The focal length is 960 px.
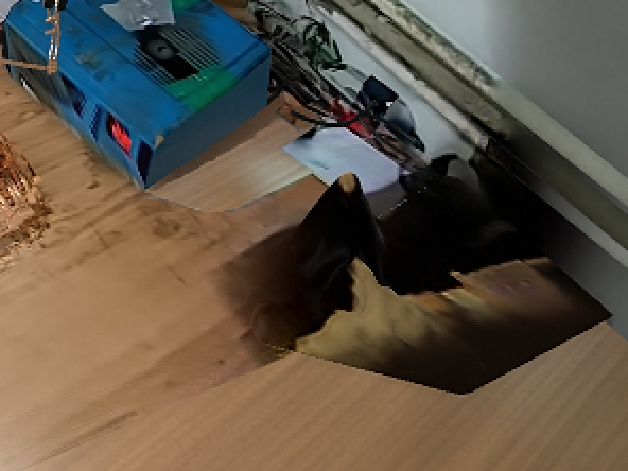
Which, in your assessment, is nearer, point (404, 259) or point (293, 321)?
point (293, 321)

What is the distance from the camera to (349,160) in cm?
119.4

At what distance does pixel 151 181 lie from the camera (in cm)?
104.3

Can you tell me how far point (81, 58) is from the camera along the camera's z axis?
1.011 metres

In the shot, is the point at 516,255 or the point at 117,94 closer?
the point at 117,94

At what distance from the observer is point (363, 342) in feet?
3.330

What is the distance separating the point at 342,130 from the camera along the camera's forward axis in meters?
1.227

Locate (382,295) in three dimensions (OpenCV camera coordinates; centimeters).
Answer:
(7.4, 6.5, 104.7)

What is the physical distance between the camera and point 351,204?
104.2cm

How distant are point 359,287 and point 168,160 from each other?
9.74 inches

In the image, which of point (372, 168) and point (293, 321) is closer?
point (293, 321)

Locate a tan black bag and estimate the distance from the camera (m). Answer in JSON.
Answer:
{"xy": [429, 289], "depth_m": 1.101}

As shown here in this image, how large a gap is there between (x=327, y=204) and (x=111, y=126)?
0.246 metres

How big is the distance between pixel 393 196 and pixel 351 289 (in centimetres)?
18.4

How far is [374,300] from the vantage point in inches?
41.08

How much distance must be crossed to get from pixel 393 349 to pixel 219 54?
0.371 metres

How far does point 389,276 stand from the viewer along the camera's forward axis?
109.1cm

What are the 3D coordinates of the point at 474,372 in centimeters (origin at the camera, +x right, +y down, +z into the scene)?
(16.9, 14.5, 104.0)
